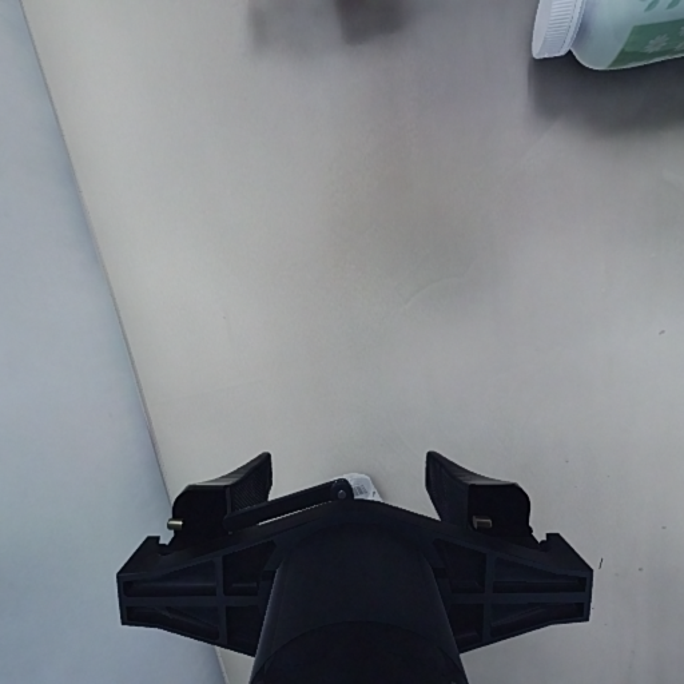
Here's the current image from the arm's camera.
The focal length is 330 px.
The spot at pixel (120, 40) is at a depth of 31 cm.
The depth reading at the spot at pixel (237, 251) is 33 cm.
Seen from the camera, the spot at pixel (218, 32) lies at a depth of 29 cm.
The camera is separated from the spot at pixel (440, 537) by 11 cm.
